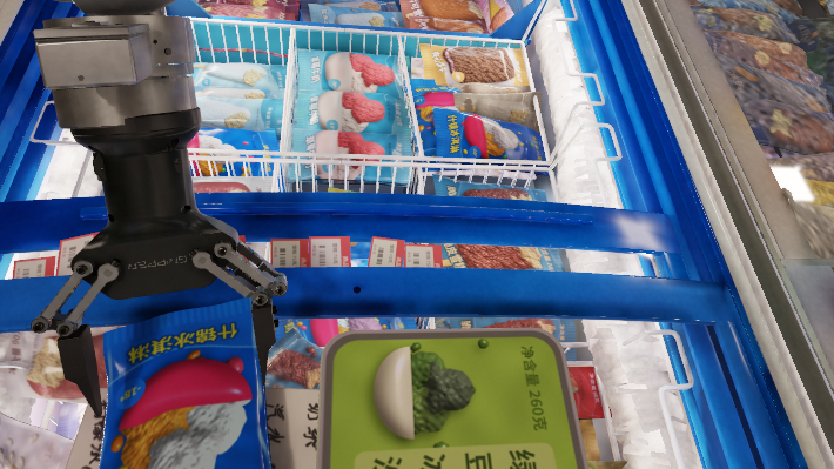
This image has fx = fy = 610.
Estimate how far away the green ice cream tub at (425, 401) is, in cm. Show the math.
Real span ≈ 18.3 cm
Edge pixels: (317, 433), (580, 424)
Span in pixels = √((580 − 317)² + (433 − 424)²) = 263 px
Distance from the camera = focal length × real span / span in pixels = 610 × 18.3 / 263 = 42.4 cm
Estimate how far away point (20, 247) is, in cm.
53.5
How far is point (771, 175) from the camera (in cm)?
70.9
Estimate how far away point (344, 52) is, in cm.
101.5
